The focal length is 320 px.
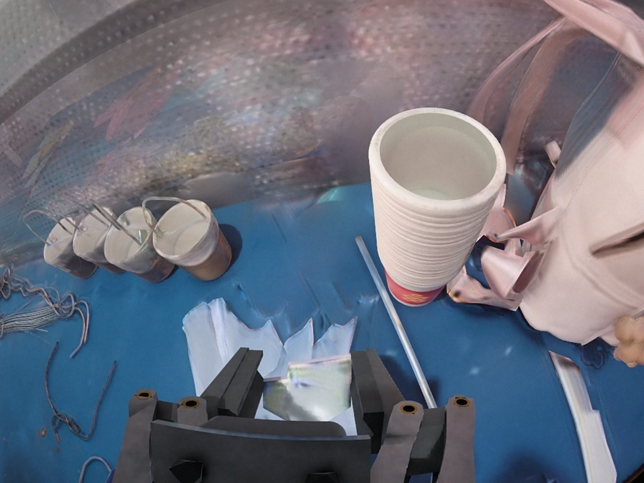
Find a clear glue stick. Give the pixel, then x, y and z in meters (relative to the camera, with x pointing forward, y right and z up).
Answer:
[371,263], at (0.311, 0.049, -0.022)

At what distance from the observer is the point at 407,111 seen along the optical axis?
16.7cm

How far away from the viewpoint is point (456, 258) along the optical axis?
182mm

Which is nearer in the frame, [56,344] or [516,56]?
[516,56]

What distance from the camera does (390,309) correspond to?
0.28 meters

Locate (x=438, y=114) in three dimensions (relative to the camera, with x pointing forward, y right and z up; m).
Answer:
(0.167, 0.068, 0.075)

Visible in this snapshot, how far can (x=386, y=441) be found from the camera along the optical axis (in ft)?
0.26

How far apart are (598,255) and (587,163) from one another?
65mm

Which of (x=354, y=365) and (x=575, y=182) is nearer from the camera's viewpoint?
(x=354, y=365)

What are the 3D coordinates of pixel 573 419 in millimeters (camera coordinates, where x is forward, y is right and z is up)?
(197, 234, -166)

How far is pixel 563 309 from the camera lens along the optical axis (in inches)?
7.91

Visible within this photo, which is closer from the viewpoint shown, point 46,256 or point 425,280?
point 425,280

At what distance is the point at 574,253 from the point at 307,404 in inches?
7.72

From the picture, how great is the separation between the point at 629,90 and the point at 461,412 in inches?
8.14

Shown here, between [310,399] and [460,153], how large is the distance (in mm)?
169

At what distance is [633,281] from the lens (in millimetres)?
135

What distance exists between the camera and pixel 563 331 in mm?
223

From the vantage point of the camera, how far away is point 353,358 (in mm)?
146
